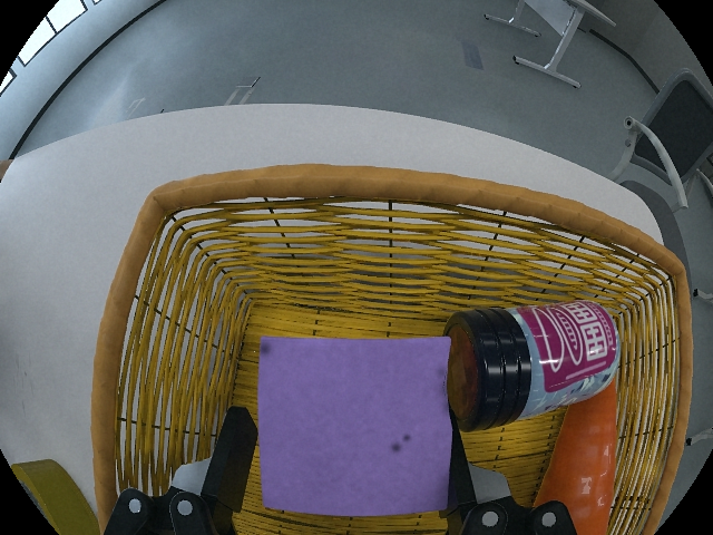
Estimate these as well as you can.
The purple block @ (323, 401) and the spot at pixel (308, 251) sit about 61 mm from each other.
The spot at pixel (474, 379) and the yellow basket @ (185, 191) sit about 126 mm from each other.
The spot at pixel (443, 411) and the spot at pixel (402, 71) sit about 1750 mm from each other.
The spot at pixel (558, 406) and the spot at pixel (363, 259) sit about 107 mm from each other.
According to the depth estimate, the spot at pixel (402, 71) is 1325 mm from the camera.
